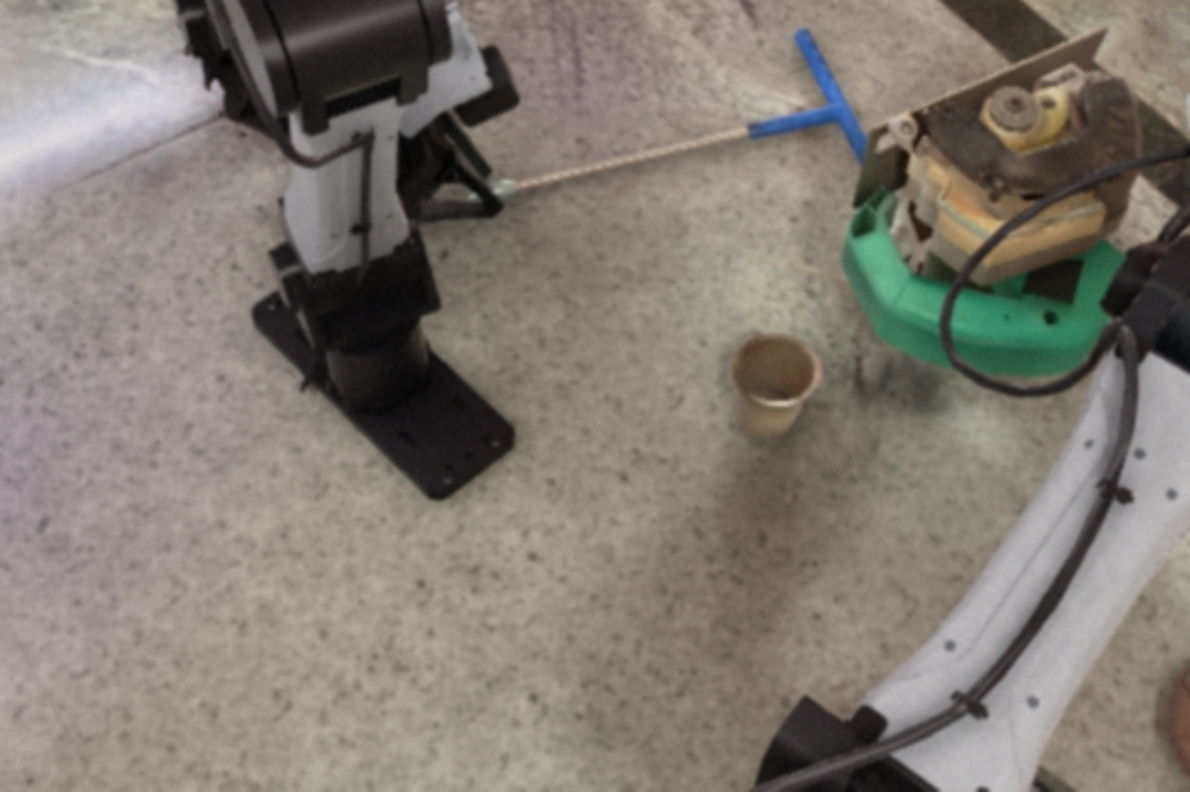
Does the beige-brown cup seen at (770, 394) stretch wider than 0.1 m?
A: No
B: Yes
A: No
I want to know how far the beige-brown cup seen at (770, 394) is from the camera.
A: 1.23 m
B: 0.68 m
A: 1.23 m
